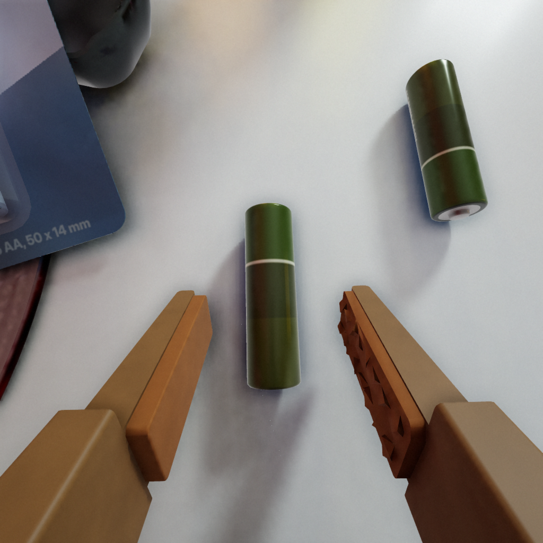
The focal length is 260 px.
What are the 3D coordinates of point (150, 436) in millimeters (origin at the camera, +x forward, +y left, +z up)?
(35, 16, -22)

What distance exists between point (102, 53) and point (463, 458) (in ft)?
0.399

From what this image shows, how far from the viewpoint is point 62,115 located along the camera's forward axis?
7.8 centimetres

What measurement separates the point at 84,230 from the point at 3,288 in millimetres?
31

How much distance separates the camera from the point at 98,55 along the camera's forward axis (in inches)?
3.12

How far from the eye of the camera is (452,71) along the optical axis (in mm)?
82

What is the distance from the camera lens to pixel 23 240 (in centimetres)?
7.9

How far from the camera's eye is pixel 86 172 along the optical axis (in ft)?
0.259

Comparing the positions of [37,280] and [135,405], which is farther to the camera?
[37,280]

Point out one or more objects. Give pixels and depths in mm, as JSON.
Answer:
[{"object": "green battery", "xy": [262, 308], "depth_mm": 67}]

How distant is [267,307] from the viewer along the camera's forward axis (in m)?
0.067

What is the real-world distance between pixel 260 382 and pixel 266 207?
0.045m

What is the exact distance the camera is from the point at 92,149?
0.079 m

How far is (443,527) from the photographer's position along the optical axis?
0.030 meters

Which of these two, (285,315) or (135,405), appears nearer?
(135,405)

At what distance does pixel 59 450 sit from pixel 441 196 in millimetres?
95

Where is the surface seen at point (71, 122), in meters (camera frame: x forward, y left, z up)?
(0.078, 0.059, 0.044)
